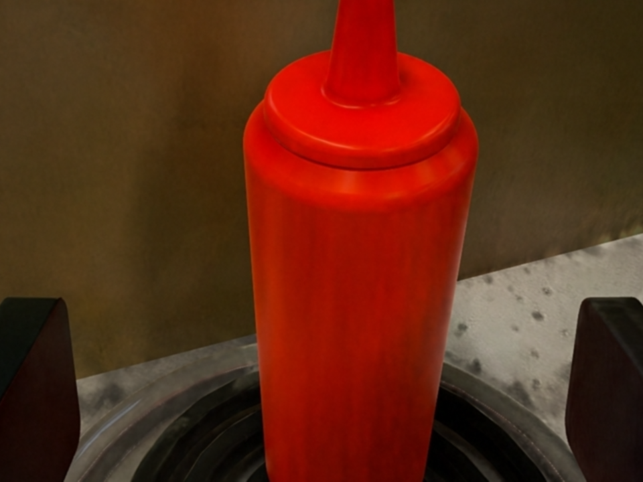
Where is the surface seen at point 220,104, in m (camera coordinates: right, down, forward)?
(-0.022, -0.030, 0.183)

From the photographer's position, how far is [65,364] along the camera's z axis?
106 mm

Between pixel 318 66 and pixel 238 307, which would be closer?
pixel 318 66

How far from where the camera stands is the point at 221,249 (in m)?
0.21

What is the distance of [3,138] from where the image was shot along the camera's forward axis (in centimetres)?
17.0

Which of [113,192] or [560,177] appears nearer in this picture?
[113,192]

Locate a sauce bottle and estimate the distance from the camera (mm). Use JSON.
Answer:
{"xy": [382, 213], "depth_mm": 112}

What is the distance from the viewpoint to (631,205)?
10.09 inches

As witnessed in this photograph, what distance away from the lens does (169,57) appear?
0.563 ft

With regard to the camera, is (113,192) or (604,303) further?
(113,192)

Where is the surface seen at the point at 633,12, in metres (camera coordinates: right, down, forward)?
(0.076, -0.056, 0.208)

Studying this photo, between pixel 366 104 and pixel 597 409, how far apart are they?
4.9 cm

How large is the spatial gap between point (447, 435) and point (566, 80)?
9.4 cm

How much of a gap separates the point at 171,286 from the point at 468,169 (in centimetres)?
11.2

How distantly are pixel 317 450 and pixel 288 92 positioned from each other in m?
0.07

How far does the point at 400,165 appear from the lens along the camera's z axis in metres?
0.11

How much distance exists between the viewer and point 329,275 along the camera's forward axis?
12.0 centimetres

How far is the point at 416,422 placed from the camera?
0.15 meters
